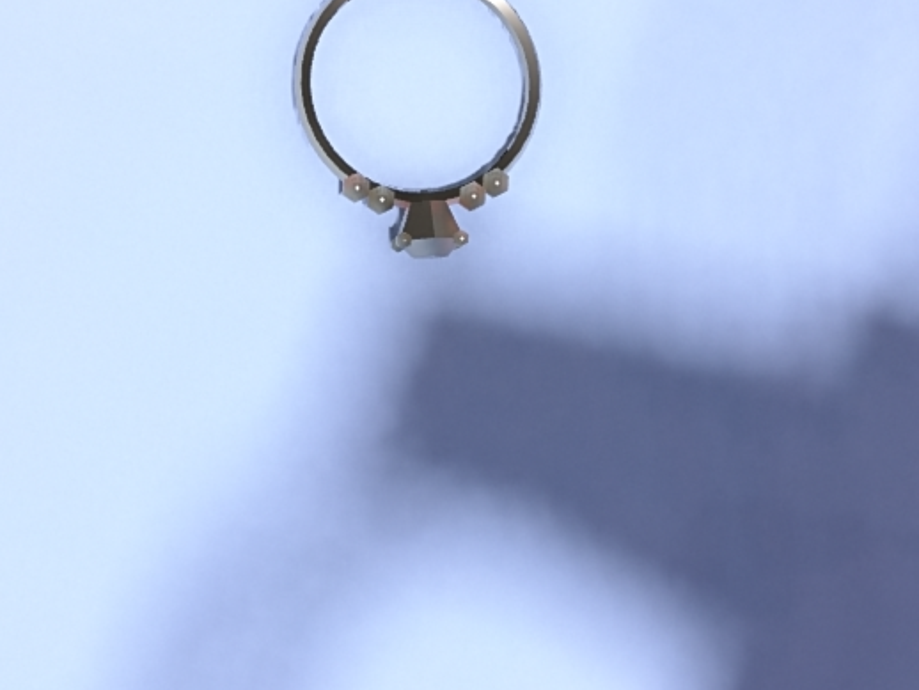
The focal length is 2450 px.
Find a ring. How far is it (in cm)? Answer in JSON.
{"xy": [430, 215], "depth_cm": 19.1}
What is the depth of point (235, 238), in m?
0.194
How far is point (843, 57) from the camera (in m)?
0.202
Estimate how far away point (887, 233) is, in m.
0.202
